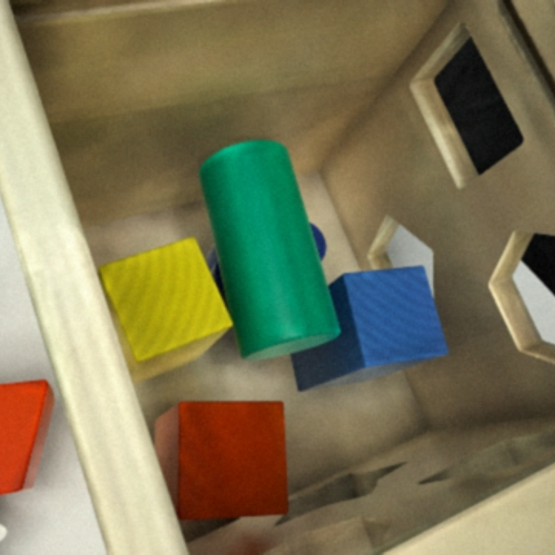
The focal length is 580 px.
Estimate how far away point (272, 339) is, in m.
0.158
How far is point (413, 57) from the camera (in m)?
0.184
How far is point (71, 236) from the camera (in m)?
0.088
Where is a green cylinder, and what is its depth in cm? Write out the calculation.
Position in the image: (279, 310)
Edge pixels: (240, 143), (292, 353)
Apparent size = √((292 − 240)² + (353 − 143)²) = 216 px
True size ≈ 6.4 cm
Depth = focal length × true size / apparent size = 580 × 6.4 / 216 = 17.2 cm
